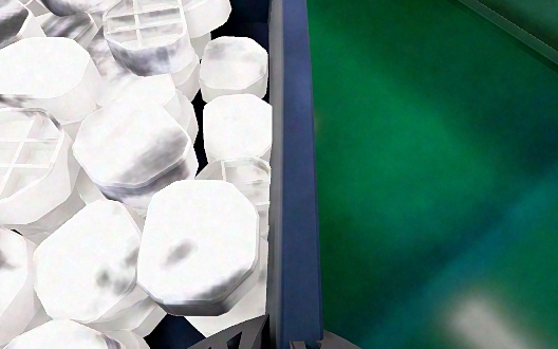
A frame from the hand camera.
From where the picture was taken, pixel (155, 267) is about 0.11 m away.
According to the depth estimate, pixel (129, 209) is 0.14 m from the camera.
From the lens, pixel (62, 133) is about 0.14 m away.
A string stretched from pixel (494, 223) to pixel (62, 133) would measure 0.24 m.
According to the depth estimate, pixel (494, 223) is 0.24 m from the camera.
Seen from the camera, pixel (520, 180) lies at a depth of 0.25 m.
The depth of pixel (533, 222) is 0.24 m.
